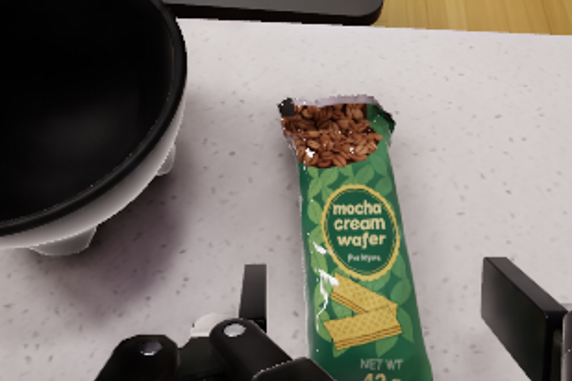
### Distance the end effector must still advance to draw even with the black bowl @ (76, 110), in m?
approximately 0.075m

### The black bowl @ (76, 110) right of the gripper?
no

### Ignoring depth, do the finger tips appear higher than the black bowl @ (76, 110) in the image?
no

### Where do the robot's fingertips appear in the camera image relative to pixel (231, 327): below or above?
above

